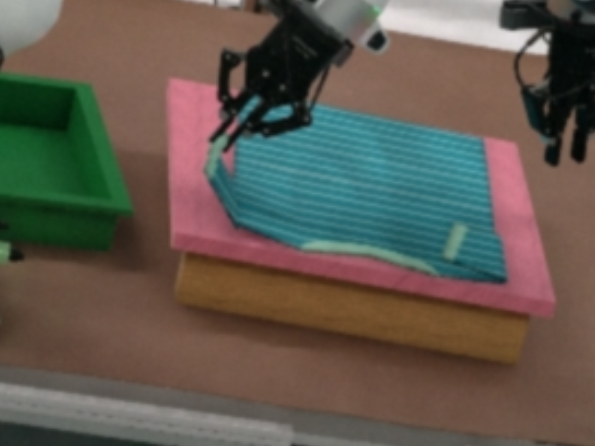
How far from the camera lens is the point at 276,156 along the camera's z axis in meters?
4.49

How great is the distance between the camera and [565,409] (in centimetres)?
426.0

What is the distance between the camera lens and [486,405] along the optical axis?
422.6 cm

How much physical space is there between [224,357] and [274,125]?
28.1 cm

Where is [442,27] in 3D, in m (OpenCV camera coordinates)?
(0.204, -0.274, 5.333)

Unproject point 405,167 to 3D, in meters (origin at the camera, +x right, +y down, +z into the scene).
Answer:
(0.129, -0.067, 4.546)

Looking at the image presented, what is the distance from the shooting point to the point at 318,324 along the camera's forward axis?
4308 millimetres

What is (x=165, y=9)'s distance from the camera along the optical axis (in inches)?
202.11

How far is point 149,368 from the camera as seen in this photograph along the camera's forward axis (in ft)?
13.53

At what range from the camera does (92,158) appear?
449.2 cm

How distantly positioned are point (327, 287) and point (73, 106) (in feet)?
1.70

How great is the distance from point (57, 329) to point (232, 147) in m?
0.43

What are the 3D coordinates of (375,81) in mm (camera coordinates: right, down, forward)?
(103, -188, 5066)

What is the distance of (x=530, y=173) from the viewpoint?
4.89m

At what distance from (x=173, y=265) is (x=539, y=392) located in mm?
448

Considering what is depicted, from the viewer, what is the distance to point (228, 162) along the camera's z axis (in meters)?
4.45
